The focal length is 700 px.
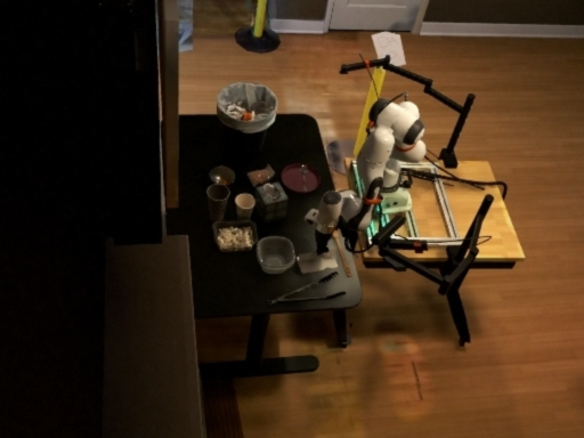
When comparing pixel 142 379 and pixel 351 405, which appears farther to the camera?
pixel 351 405

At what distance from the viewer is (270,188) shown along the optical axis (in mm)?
3094

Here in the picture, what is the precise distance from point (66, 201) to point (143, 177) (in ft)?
1.31

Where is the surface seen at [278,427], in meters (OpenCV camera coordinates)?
(-0.062, 0.979, 3.294)

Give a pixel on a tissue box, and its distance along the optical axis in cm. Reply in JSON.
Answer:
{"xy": [266, 203], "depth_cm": 304.1}

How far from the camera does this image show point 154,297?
1.20 m

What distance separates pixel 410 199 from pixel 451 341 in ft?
3.14

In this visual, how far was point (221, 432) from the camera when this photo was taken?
3.24 metres

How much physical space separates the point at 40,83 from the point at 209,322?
2507 millimetres

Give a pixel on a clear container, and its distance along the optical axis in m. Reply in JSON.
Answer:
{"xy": [235, 225], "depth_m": 3.046}

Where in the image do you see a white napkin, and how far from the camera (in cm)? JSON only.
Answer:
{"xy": [319, 260], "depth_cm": 303.8}

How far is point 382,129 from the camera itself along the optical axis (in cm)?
258.2

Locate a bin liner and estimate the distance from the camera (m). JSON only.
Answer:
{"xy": [259, 94], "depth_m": 3.342}

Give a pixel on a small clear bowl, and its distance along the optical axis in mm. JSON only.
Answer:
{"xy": [224, 172], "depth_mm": 3271}

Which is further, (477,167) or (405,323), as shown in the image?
(405,323)

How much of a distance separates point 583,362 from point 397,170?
1.65 m

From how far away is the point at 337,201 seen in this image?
270.7cm

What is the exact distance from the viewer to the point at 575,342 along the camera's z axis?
3823 millimetres

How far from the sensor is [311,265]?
118.75 inches

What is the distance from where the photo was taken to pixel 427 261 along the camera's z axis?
3080 millimetres

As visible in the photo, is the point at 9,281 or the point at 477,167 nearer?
the point at 9,281

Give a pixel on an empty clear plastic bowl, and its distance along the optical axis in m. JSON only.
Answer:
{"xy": [277, 249], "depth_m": 3.018}

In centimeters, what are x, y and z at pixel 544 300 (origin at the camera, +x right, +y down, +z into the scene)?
(143.8, 46.4, 398.7)
